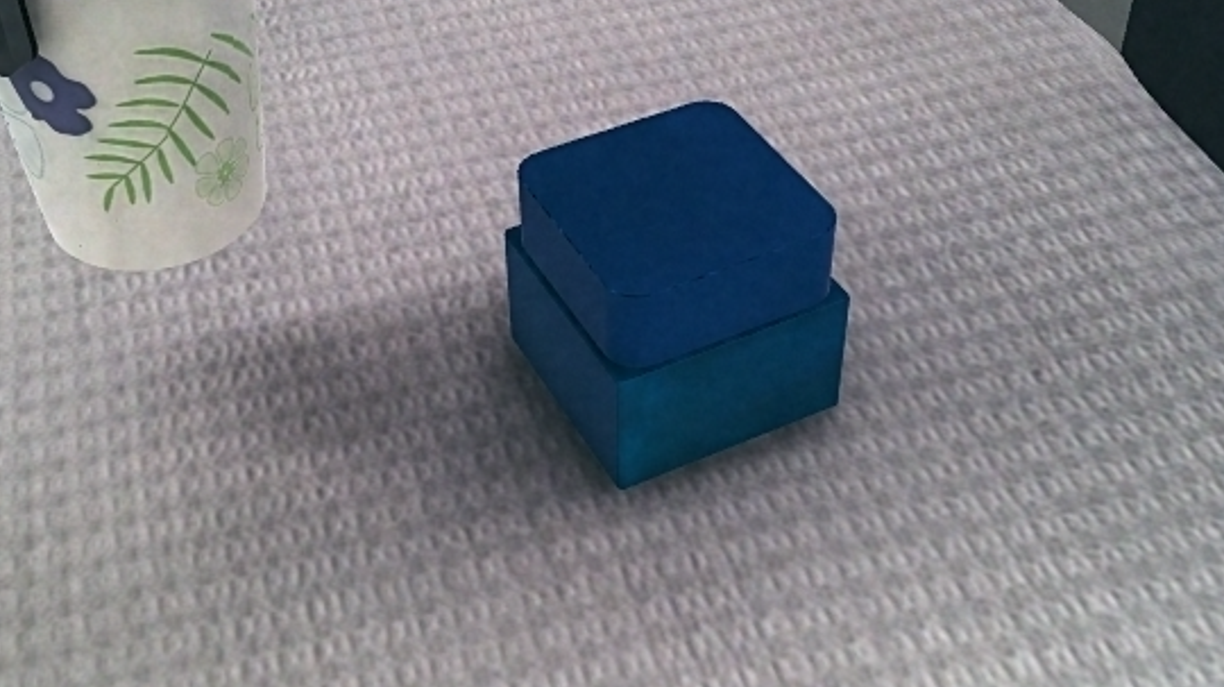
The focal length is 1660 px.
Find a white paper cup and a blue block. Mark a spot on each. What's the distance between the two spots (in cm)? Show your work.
White paper cup: pixel (182, 62), depth ~ 34.0 cm
Blue block: pixel (660, 334), depth ~ 37.0 cm
Gap across the image ~ 11.5 cm
Depth gap = 37.0 - 34.0 = 3.0 cm
Total distance = sqrt(gap across the image**2 + depth gap**2) = sqrt(11.5**2 + 3.0**2) = 11.9 cm
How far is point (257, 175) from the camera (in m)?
0.381
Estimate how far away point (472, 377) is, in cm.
42.9
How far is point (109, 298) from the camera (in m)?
0.456
